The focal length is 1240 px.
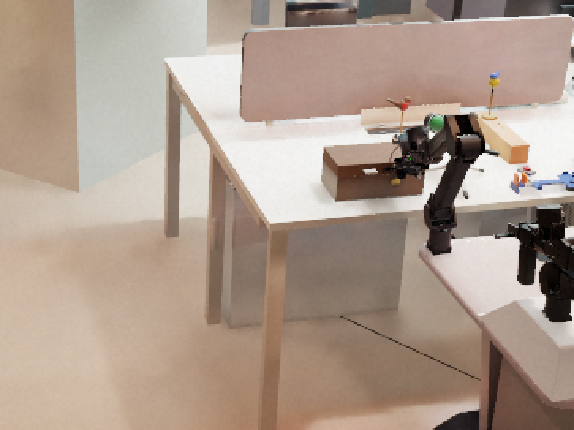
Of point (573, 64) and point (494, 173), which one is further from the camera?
point (573, 64)

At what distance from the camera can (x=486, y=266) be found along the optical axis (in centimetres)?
336.0

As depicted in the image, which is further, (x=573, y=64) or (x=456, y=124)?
(x=573, y=64)

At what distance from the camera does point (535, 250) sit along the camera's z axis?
2.932m

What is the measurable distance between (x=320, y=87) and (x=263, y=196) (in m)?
0.636

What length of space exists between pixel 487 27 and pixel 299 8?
0.648 m

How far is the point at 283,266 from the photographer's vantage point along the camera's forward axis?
3617mm

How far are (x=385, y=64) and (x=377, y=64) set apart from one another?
0.029 meters

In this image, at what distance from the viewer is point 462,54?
14.026ft

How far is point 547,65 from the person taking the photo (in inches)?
173.12

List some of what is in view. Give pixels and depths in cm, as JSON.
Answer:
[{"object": "blue bracket", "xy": [573, 177], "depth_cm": 387.1}]

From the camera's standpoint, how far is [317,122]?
13.909 ft

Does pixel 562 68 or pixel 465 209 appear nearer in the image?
pixel 465 209

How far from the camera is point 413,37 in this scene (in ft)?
13.743

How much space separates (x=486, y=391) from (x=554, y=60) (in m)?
1.396

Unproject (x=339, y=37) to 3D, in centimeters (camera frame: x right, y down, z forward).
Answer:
(17.3, -58.9, 410.8)

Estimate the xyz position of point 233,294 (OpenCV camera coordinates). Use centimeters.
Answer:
(-19.0, 28.2, 436.5)

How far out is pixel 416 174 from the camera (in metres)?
3.567
